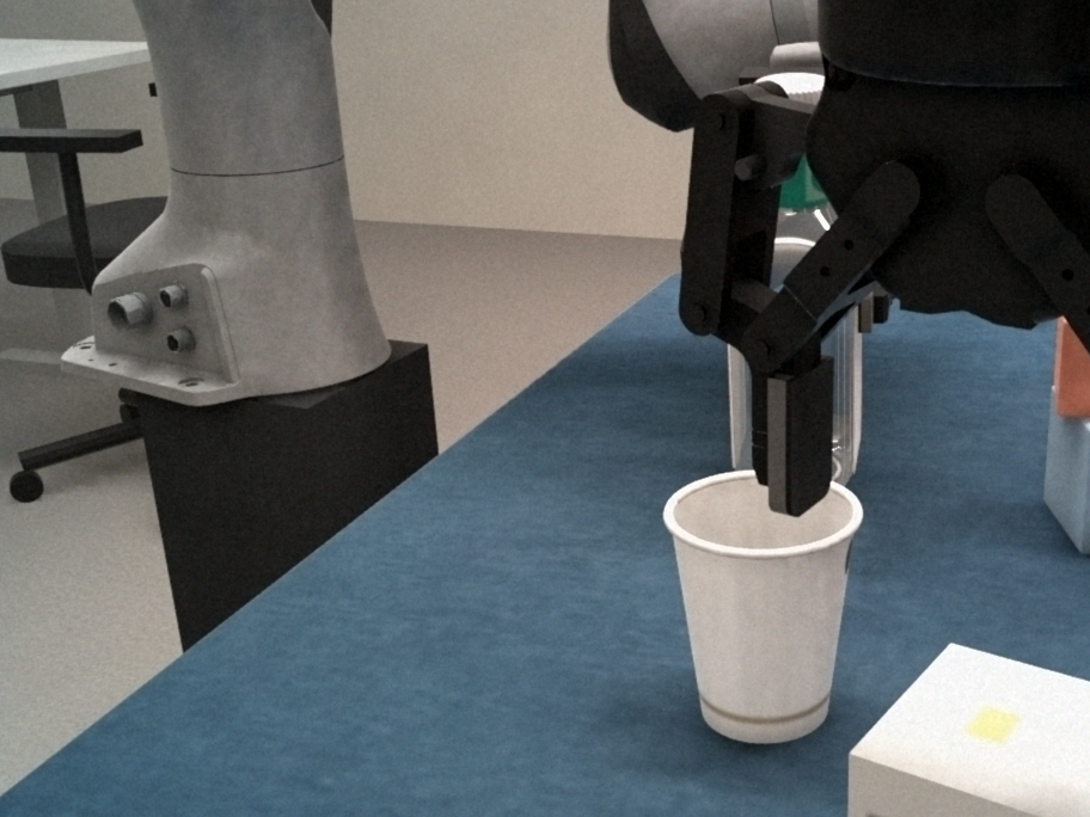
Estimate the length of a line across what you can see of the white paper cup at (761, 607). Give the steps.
Real size ≈ 6.1 cm
Endpoints: (683, 597), (841, 619)
Size in pixels = √((841 - 683)² + (619 - 597)²) = 160 px
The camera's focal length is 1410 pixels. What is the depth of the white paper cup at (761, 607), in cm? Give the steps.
Distance = focal length · real size / size in pixels = 1410 · 6.1 / 160 = 53.8 cm
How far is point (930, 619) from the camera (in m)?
0.633
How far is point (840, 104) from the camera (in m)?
0.307
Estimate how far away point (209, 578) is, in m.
0.984
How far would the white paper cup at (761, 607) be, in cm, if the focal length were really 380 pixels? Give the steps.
Distance = focal length · real size / size in pixels = 380 · 6.1 / 160 = 14.5 cm
